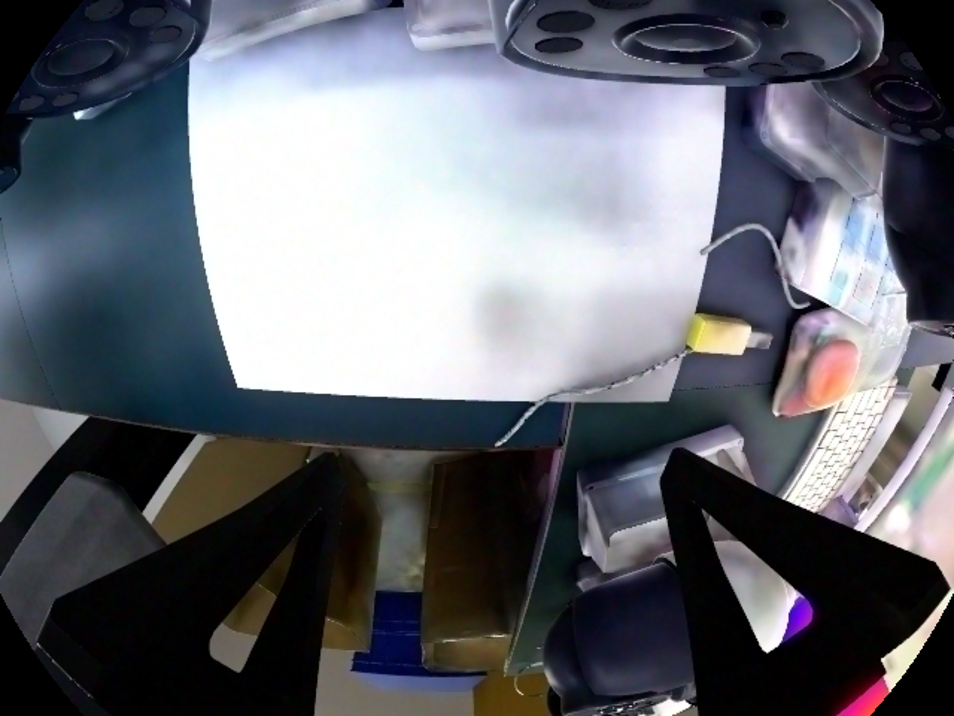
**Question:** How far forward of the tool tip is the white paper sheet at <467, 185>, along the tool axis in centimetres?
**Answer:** About 11.9 centimeters.

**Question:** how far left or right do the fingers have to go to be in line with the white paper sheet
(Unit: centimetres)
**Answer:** 1.3 centimeters left.

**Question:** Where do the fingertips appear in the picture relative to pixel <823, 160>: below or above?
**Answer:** Below.

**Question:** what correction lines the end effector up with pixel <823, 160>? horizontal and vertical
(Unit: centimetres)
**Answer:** 18.3 centimeters right; 11.0 centimeters up.

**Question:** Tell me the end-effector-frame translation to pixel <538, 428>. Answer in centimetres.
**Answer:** 3.3 centimeters right; 8.8 centimeters down; 12.3 centimeters forward.

